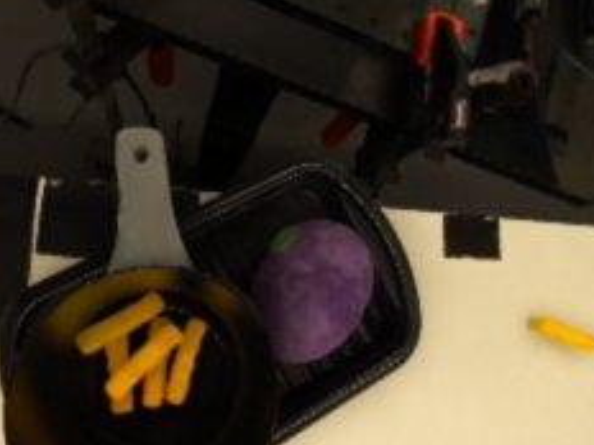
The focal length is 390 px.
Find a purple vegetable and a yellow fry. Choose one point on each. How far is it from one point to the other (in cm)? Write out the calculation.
Purple vegetable: pixel (318, 315), depth ≈ 20.6 cm
Yellow fry: pixel (121, 382), depth ≈ 22.0 cm
Difference across the image ≈ 11.6 cm
Depth difference = 22.0 - 20.6 = 1.4 cm
Distance = √(difference across the image² + depth difference²) = √(11.6² + 1.4²) = 11.7 cm
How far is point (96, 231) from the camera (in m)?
0.254
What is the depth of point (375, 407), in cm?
27.9
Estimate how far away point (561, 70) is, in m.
0.330
